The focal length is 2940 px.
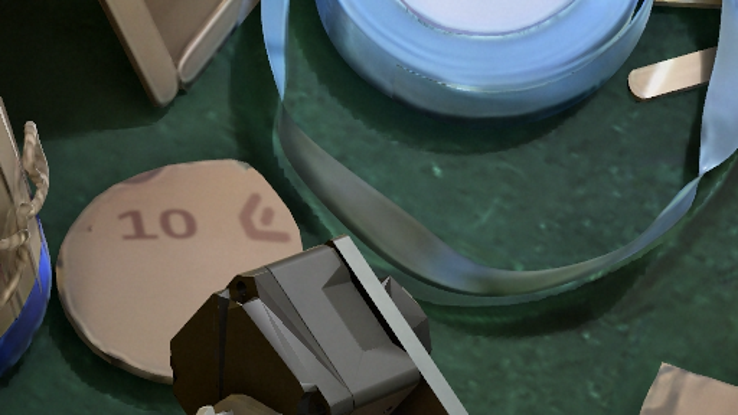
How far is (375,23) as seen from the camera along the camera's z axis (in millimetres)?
738

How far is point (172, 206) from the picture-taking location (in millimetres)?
727

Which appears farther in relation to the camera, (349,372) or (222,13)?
(222,13)

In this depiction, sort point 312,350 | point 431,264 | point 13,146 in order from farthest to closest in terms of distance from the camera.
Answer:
1. point 431,264
2. point 13,146
3. point 312,350

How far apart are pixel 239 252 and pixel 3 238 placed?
2.96 inches

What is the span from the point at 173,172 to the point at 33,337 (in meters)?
0.055

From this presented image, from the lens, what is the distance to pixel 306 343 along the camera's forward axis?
41.2cm

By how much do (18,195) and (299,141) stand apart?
0.086 meters

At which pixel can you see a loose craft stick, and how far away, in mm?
[698, 64], 760 mm

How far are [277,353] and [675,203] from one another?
1.082ft

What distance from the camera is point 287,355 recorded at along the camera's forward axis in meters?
0.409

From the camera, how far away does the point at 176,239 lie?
72.3 centimetres

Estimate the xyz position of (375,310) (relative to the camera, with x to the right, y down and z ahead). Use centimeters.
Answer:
(0.1, 1.5, 42.3)

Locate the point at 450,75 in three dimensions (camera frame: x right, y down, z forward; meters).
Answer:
(0.020, -0.033, 0.732)

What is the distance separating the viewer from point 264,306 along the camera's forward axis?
41.2 centimetres

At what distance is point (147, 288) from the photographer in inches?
28.23

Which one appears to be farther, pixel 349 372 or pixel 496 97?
pixel 496 97

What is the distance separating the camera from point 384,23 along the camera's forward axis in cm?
73.8
